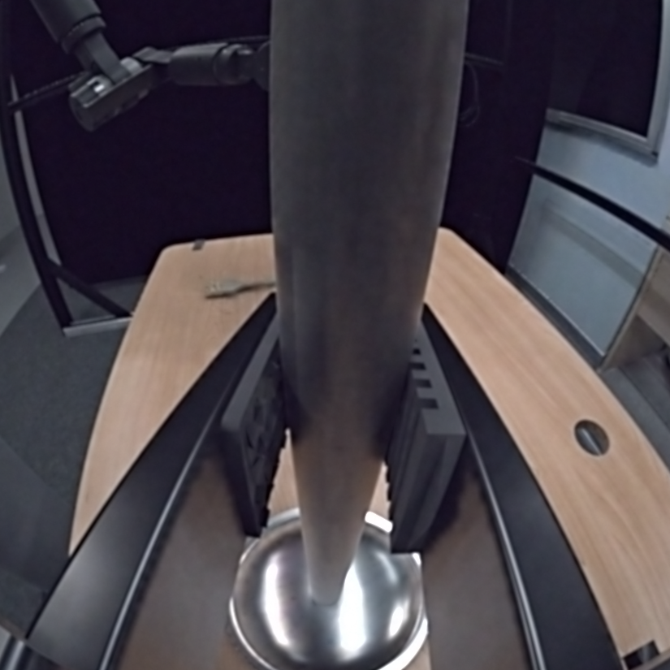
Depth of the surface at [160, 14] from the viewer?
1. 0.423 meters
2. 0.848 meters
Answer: 2
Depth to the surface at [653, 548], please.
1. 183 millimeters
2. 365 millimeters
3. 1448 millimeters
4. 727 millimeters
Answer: 1
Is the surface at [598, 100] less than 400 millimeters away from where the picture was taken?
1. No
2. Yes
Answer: 1
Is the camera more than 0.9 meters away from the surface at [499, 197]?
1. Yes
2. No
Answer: 1
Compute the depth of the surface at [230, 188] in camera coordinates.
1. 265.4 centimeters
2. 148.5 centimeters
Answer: 2
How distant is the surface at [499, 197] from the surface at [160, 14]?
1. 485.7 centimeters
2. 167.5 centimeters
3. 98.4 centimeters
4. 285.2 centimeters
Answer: 2
